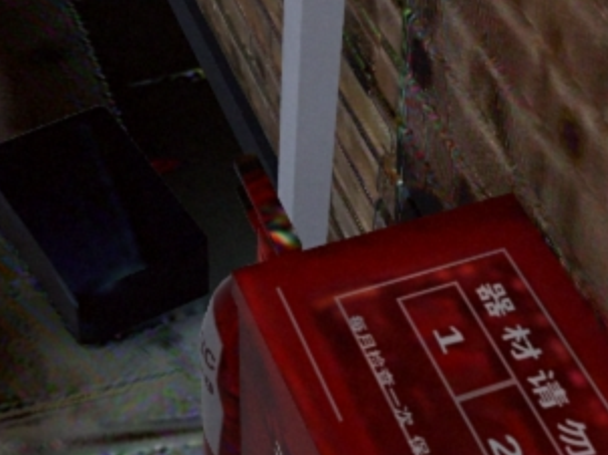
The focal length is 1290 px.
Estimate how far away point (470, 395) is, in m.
0.775
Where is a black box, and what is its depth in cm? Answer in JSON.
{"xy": [57, 212], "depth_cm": 142.4}
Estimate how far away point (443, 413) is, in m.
0.766
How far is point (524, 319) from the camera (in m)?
0.818
